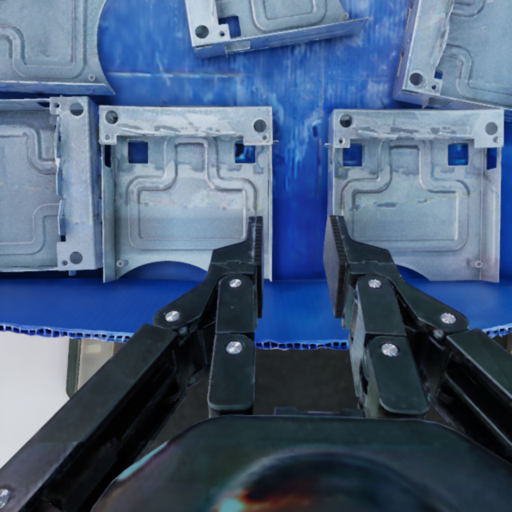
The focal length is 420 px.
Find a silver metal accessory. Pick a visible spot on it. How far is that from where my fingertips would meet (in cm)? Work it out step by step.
Where the fingertips would meet: at (294, 236), depth ≈ 16.7 cm
Silver metal accessory: at (420, 230), depth ≈ 29.1 cm
Forward = object depth − fingertip depth = 29.1 − 16.7 = 12.4 cm
Right of the fingertips ≈ 10.0 cm
Down from the fingertips ≈ -1.0 cm
Straight-line distance = √(forward² + right² + down²) = √(12.4² + 10.0² + (-1.0)²) = 16.0 cm
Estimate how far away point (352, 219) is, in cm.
28.9
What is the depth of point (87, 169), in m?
0.26
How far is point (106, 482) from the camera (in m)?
0.09
